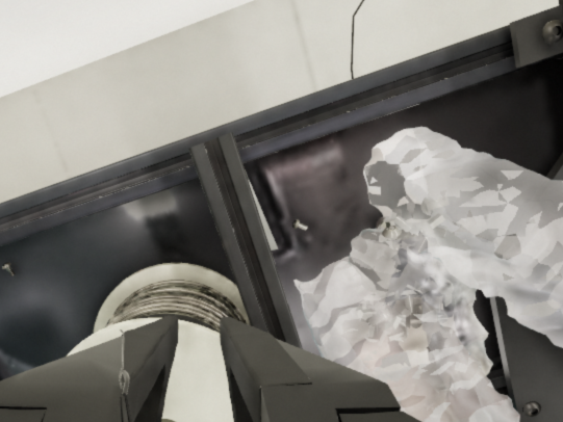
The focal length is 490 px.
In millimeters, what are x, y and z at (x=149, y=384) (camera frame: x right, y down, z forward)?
(-32, 41, 110)

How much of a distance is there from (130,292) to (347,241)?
120 millimetres

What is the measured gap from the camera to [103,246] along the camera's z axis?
0.840 feet

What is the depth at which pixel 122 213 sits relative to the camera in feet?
0.837

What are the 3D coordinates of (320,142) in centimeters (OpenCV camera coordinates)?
(1.7, -3.3, 26.4)

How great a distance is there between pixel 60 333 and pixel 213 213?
0.123 metres

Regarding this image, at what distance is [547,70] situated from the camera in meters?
0.274

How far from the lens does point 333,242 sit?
0.272 m

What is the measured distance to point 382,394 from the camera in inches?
3.59

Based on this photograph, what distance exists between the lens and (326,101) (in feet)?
0.791

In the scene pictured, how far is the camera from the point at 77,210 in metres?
0.232

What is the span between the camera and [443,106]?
0.270 metres

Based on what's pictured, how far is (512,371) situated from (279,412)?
20.5 centimetres

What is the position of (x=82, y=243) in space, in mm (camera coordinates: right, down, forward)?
(-108, 17, 254)

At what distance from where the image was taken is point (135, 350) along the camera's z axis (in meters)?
0.112
